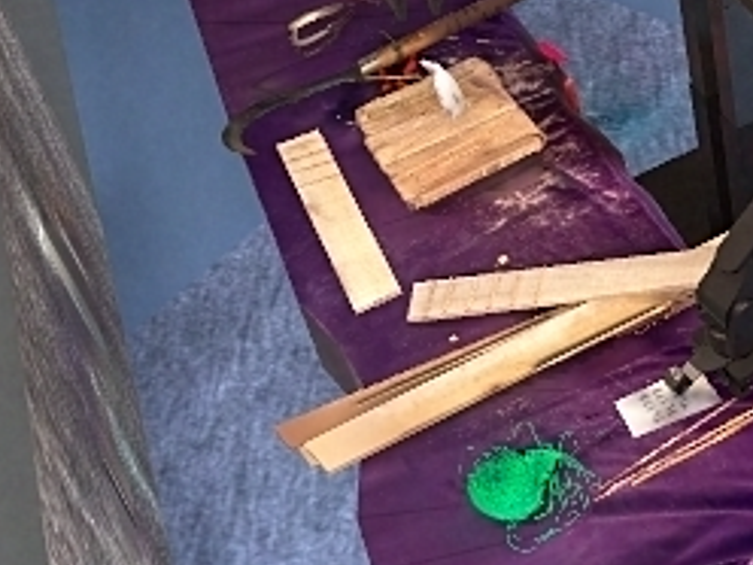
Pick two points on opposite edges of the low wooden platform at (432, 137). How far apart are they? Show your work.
Actual span ≈ 23.0 cm
Endpoints: (380, 164), (512, 98)
Span in pixels = √((512 − 380)² + (164 − 98)²) = 148 px
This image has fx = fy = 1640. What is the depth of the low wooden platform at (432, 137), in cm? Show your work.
Distance = focal length × actual span ÷ span in pixels = 1640 × 23.0 ÷ 148 = 254.9 cm
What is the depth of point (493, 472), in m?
2.048
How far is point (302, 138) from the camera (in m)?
2.650
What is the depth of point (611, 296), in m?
2.238
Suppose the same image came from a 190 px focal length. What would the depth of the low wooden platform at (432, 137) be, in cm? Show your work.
Distance = focal length × actual span ÷ span in pixels = 190 × 23.0 ÷ 148 = 29.5 cm
